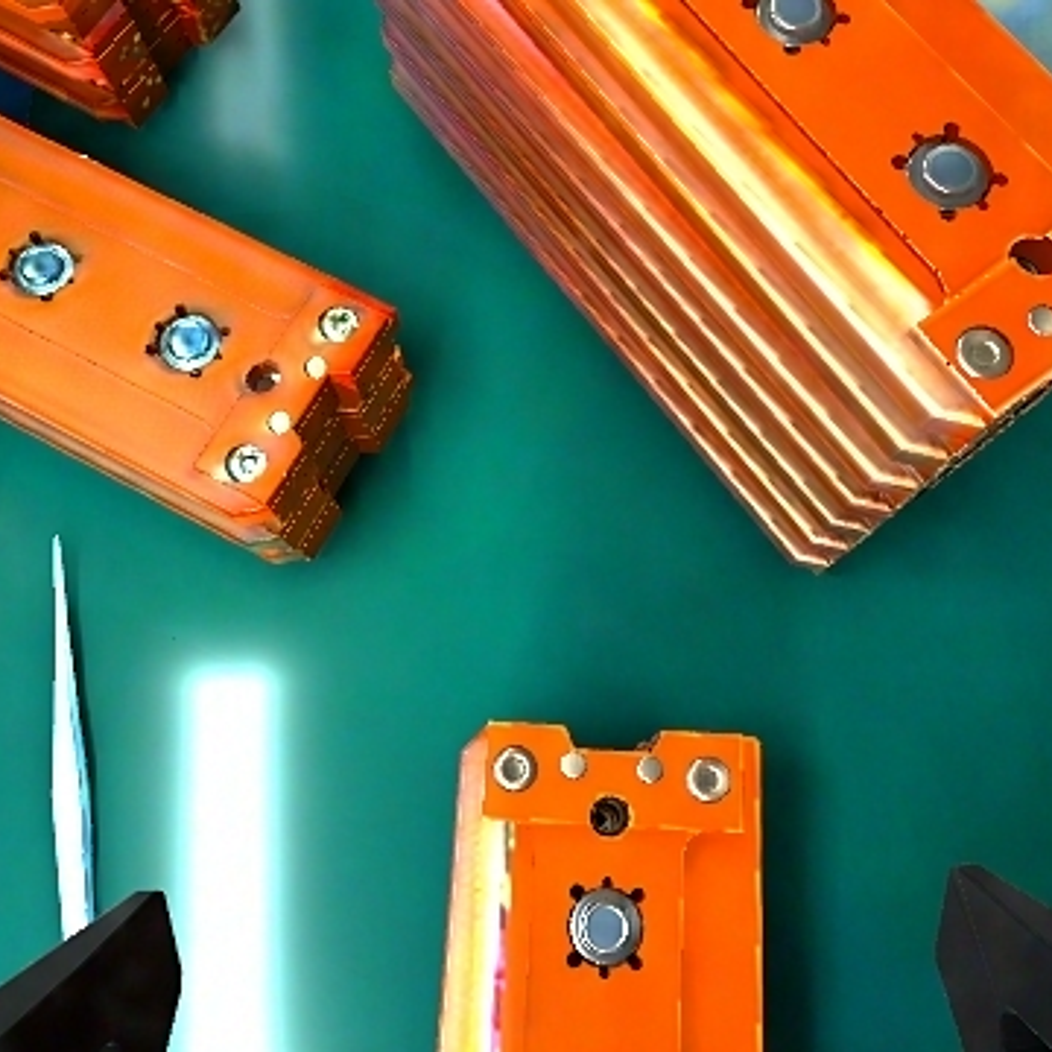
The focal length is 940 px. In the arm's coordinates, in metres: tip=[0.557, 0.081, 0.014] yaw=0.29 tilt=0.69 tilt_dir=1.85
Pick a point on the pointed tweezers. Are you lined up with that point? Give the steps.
Pointed tweezers: pixel (68, 807)
Where the gripper would land if it went straight down: (554, 875)
Offset right in the image ≈ -0.112 m
Offset up in the image ≈ 0.016 m
Image right, in the arm's axes = (cos(yaw), sin(yaw)) = (cos(0.29), sin(0.29)) = (0.958, 0.286)
Image up, in the arm's axes = (-sin(yaw), cos(yaw)) = (-0.286, 0.958)
Move = offset right * image right + offset up * image up = -0.112 * (0.958, 0.286) + 0.016 * (-0.286, 0.958) = (-0.112, -0.017) m
Goal = tip + move = (0.557, 0.081) + (-0.112, -0.017) = (0.445, 0.064) m
Length of the move = sqrt((-0.112)^2 + (-0.017)^2) = 0.113 m
Lined up (within 0.02 m)? 0.113 >= 0.02, so no
